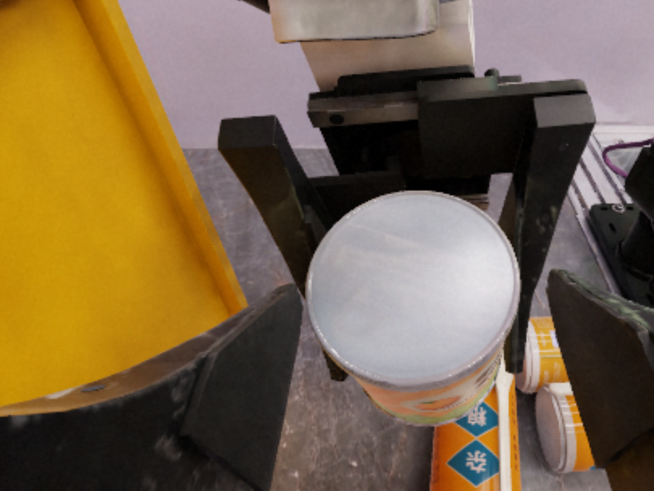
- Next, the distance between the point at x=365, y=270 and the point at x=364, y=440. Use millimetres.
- 272 millimeters.
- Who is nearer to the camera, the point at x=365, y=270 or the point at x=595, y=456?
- The point at x=595, y=456.
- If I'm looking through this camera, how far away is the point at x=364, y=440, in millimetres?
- 377 millimeters.
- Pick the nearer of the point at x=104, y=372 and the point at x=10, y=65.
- The point at x=10, y=65.
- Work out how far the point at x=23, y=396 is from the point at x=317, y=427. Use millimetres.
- 256 millimeters.
